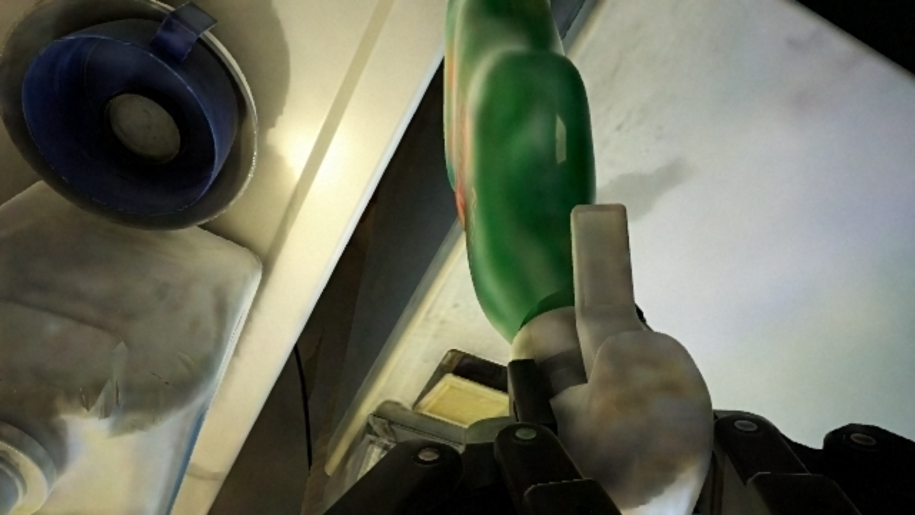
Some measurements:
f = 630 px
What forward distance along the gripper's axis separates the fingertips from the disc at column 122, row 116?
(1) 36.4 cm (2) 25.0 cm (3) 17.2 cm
2
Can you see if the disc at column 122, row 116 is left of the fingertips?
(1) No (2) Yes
2
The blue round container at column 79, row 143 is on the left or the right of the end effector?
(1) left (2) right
1
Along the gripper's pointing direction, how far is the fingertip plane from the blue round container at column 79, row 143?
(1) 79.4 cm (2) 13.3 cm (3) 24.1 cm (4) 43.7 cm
3
